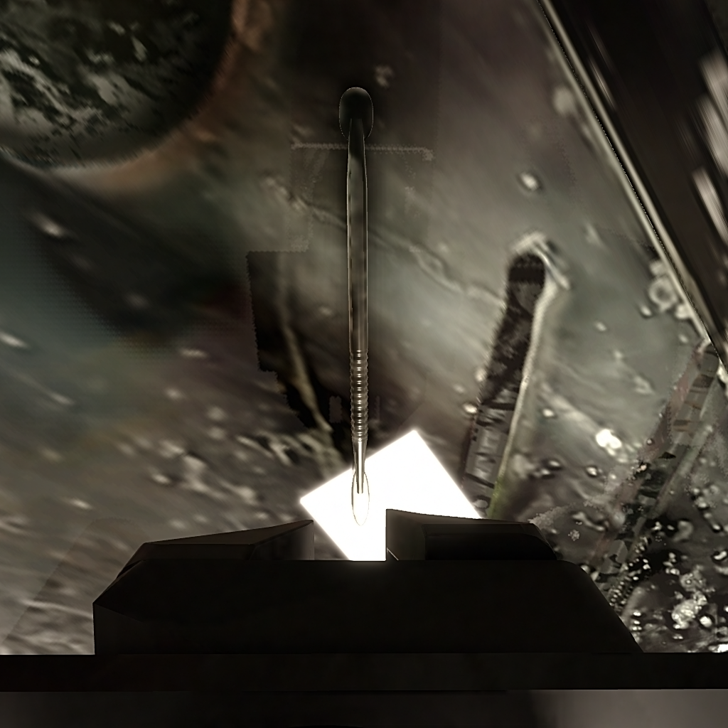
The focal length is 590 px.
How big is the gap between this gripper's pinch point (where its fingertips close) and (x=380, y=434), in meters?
0.033

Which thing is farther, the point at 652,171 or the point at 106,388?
the point at 106,388

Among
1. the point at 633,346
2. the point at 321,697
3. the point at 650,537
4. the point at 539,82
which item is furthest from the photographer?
the point at 650,537

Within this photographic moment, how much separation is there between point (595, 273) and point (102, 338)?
142mm

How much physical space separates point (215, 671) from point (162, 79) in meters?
0.138

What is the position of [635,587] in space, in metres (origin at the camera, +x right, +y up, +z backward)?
(0.094, -0.077, -0.205)

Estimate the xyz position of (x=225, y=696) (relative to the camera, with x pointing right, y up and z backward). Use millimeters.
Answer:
(-14, -34, -61)

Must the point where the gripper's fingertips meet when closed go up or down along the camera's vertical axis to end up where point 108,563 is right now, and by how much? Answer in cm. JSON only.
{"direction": "down", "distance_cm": 1.9}

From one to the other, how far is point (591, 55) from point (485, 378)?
8.8cm

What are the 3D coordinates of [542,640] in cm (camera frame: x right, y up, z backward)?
(2.1, -3.3, -7.0)

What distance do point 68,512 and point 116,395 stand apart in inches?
1.88

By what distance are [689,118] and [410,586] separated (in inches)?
5.52

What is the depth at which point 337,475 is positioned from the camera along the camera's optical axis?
18.9 centimetres

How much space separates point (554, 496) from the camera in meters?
0.192

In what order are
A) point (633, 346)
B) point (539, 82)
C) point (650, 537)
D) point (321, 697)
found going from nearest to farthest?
point (321, 697)
point (539, 82)
point (633, 346)
point (650, 537)

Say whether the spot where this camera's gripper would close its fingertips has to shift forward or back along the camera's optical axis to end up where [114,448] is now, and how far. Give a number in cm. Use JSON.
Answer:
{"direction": "forward", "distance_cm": 1.9}

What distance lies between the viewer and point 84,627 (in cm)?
21.2

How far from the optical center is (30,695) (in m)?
0.060

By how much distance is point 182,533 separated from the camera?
0.197m

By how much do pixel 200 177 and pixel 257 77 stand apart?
2.9cm

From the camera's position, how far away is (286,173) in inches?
6.12

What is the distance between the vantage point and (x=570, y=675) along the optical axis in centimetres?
6.3

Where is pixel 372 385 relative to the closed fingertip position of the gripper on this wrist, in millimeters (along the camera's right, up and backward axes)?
(7, 42, -11)

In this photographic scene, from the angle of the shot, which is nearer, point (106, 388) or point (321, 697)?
point (321, 697)

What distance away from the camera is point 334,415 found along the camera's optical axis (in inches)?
7.13

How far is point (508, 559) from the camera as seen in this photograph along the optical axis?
0.090 m

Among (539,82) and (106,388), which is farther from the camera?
(106,388)
